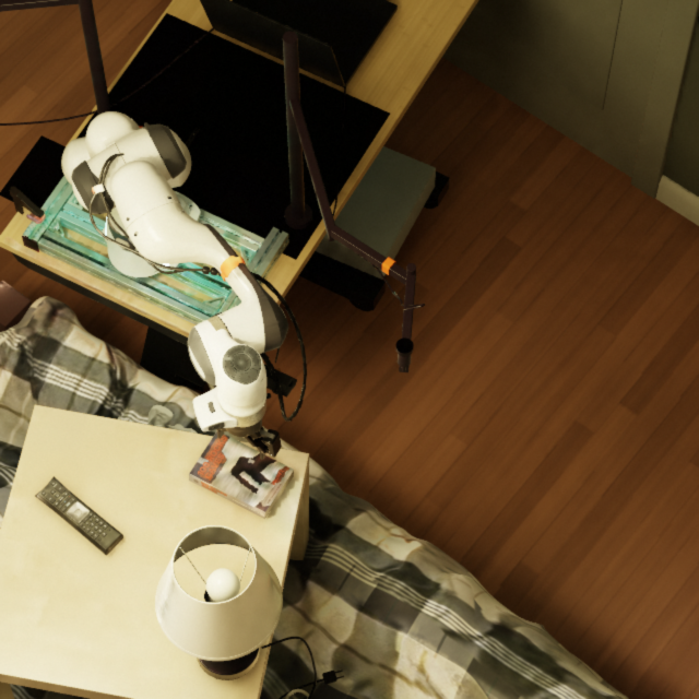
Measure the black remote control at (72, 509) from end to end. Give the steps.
Real size ≈ 18.2 cm
Edges: (44, 486), (115, 546)
Size in pixels = sqrt((115 - 44)^2 + (546 - 486)^2) = 93 px
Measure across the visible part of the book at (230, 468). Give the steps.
Real size ≈ 17.4 cm
Edges: (201, 454), (280, 494)
Size in pixels = sqrt((280 - 201)^2 + (494 - 454)^2) = 89 px
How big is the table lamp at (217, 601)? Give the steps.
Real size ≈ 22.6 cm
Edges: (188, 654), (250, 543)
Size in pixels = sqrt((250 - 188)^2 + (654 - 543)^2) = 127 px
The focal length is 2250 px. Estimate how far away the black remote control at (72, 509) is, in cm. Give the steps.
Distance = focal length * real size / size in pixels = 2250 * 18.2 / 93 = 440.3 cm
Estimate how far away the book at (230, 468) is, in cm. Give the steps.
Distance = focal length * real size / size in pixels = 2250 * 17.4 / 89 = 439.9 cm
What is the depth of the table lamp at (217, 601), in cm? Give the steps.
Distance = focal length * real size / size in pixels = 2250 * 22.6 / 127 = 400.4 cm
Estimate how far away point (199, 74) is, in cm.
506.4
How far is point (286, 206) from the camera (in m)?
4.90
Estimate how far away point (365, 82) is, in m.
5.05
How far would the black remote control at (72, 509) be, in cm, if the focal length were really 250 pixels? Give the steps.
Distance = focal length * real size / size in pixels = 250 * 18.2 / 93 = 48.9 cm
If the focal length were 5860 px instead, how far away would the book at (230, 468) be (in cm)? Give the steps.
Distance = focal length * real size / size in pixels = 5860 * 17.4 / 89 = 1145.7 cm
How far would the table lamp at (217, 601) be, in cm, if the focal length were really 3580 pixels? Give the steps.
Distance = focal length * real size / size in pixels = 3580 * 22.6 / 127 = 637.1 cm
